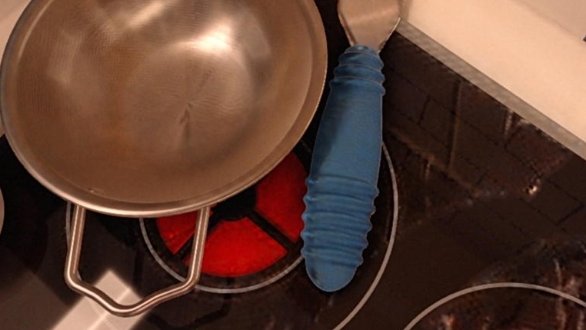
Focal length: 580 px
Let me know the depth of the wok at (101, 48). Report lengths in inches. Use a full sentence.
The camera sees the wok at (101, 48) at a depth of 8.2 inches.
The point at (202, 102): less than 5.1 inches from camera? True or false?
false
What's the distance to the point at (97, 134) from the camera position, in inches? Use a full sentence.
The range from the camera to the point at (97, 134) is 7.8 inches.
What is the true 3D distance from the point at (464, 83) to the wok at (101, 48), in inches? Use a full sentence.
Measured in 3D, the distance from the point at (464, 83) to the wok at (101, 48) is 5.0 inches.
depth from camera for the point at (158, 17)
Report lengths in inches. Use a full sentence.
From where the picture was taken, the point at (158, 17) is about 8.4 inches away.
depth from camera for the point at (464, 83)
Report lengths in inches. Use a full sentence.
The range from the camera to the point at (464, 83) is 8.0 inches.
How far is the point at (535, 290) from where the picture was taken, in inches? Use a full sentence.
In camera coordinates, the point at (535, 290) has a depth of 7.0 inches.
